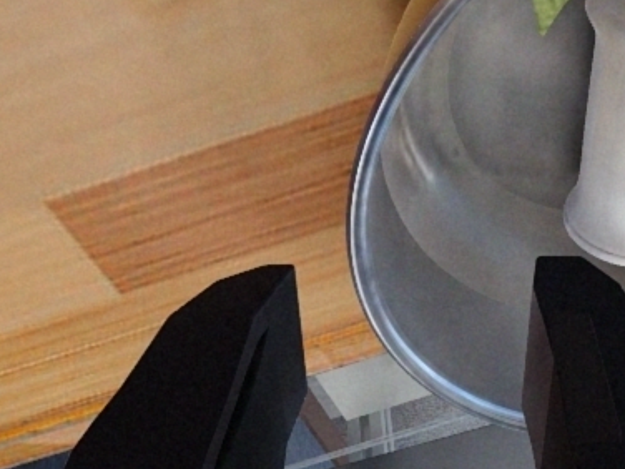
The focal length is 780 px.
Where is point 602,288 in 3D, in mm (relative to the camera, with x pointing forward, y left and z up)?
(96, -37, -7)

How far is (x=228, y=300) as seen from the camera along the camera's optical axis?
98 millimetres

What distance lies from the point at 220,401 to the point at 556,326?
40 millimetres

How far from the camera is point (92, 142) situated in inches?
6.79

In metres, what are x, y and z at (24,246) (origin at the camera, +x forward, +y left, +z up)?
(0.191, 0.065, -0.003)

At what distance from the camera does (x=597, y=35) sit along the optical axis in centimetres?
13.1

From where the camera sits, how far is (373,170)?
0.111 metres

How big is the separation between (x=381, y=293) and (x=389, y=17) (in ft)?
0.191

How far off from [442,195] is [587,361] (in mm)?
87

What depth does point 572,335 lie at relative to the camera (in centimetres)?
8.9

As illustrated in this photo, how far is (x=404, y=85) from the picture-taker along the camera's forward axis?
0.334ft

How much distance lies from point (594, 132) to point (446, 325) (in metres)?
0.047

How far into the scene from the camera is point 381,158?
0.144m

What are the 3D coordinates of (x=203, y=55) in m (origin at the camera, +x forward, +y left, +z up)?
(0.160, 0.021, 0.035)

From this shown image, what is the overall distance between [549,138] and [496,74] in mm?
21

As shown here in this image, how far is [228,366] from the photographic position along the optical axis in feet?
0.285

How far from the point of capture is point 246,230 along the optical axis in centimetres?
18.9
